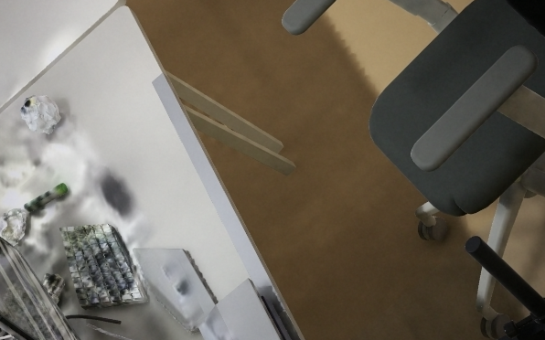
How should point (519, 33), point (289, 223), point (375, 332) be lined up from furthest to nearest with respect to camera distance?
1. point (289, 223)
2. point (375, 332)
3. point (519, 33)

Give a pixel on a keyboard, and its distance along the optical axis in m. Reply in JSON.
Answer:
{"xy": [98, 286], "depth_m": 4.238}

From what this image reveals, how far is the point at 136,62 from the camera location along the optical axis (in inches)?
183.29

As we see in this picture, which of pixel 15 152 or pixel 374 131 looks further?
pixel 15 152

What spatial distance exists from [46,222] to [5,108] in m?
0.509

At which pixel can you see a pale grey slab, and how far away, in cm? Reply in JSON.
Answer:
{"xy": [174, 289], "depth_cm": 408.7}

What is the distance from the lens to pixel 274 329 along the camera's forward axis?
377.4 centimetres

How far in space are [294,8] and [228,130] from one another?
71.9cm

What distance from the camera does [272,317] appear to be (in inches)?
150.42

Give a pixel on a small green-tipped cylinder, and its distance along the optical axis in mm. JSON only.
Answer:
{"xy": [55, 194], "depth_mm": 4533}

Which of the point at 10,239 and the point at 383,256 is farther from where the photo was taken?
the point at 383,256

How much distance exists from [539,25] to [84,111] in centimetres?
124.0

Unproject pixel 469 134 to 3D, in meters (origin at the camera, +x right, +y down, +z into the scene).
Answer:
(0.392, -0.070, 3.869)

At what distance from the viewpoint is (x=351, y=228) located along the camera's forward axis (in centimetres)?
497.4

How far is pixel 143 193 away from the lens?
435.8cm

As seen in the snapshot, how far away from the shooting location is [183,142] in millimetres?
4370

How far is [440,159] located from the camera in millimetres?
3870

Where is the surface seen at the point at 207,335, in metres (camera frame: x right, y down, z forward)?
(-0.131, 0.333, 3.902)

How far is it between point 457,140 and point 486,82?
136mm

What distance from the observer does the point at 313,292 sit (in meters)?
4.930
